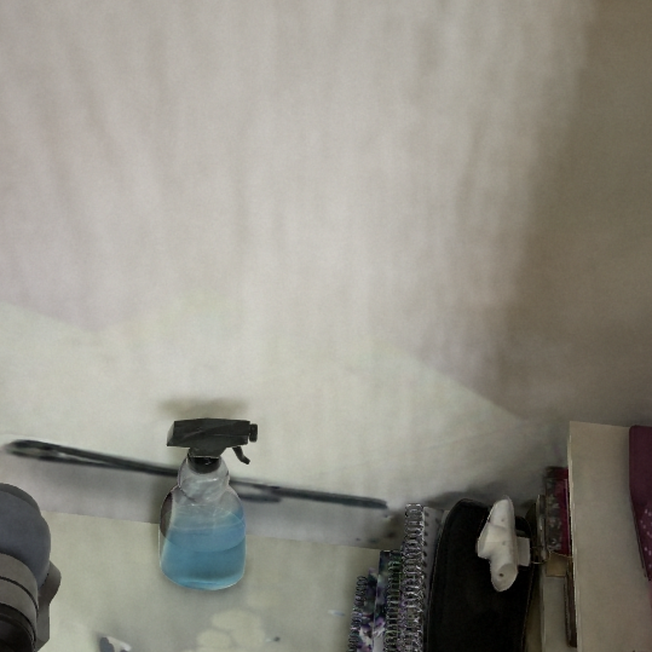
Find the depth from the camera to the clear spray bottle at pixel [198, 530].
1184 millimeters
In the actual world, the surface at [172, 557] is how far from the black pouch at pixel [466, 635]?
330 millimeters
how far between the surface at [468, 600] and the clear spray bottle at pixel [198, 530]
282 millimeters
